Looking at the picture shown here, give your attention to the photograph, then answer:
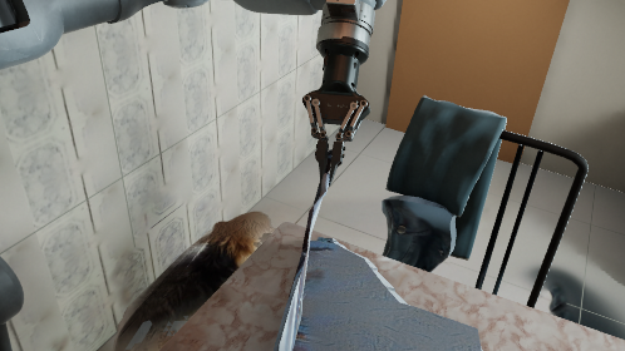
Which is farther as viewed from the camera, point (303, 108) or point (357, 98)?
point (303, 108)

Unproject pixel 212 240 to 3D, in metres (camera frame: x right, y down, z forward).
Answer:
(-0.359, 0.235, 1.972)

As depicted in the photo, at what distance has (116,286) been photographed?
181.2 cm

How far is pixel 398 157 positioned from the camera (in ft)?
4.249

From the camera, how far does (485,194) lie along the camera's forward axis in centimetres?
133.9

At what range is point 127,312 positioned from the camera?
185.4 centimetres

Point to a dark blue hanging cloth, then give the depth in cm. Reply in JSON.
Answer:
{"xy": [459, 149], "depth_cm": 122.8}

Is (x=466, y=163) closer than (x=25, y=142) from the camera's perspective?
Yes

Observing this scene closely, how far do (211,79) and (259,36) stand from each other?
1.046 ft

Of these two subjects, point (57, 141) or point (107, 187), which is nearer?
point (57, 141)

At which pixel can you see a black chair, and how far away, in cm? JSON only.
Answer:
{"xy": [551, 250], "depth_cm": 128.2}

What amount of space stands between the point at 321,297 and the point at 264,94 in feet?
4.721

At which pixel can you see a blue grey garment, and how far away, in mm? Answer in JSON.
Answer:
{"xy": [324, 339], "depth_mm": 921}

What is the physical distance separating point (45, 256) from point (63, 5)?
0.949m

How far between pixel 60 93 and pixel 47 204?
0.299m

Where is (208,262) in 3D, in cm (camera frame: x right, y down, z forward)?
(-34.8, 29.7, 184.3)

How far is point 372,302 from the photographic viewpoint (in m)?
0.997

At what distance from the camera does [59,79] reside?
4.530 feet

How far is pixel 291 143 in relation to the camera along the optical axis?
268.6 cm

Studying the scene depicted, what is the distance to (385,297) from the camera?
3.316 feet
